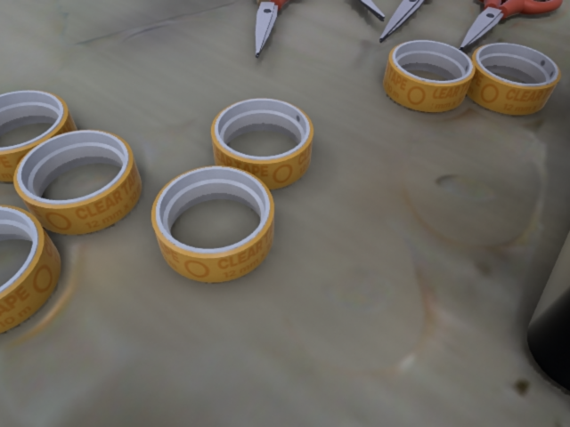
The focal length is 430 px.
[request] What's the spatial distance between the surface at x=330, y=106 and the orange tape roll seen at x=43, y=277? Use mm. Return JSON.
[reply] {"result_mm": 120}
[request] What's the straight distance from the surface at x=53, y=409 over to the surface at x=213, y=362? Use mm. Return JSON.
[reply] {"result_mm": 37}
[request] How far off is the orange tape roll seen at x=43, y=277 from whoever took this picture? Use mm. Return JSON.
[reply] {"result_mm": 111}
[request] how far between the surface at x=562, y=68 and the surface at x=343, y=195
Use mm. Return JSON.
[reply] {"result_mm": 136}
[request] Which one is more distant from the lens: the surface at x=343, y=195 or the surface at x=213, y=362? Return JSON.
[reply] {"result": "surface at x=343, y=195"}
[request] Does the surface at x=53, y=409 appear deeper in the image than the surface at x=330, y=106? Return JSON.
[reply] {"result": false}
[request] How far off is the surface at x=562, y=68 from whoever took this picture? Use mm. Return JSON.
[reply] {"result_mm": 199}
[request] Based on this photo, what's the distance between the surface at x=529, y=157 and the surface at x=222, y=286? Use mm. Return JSON.
[reply] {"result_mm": 121}
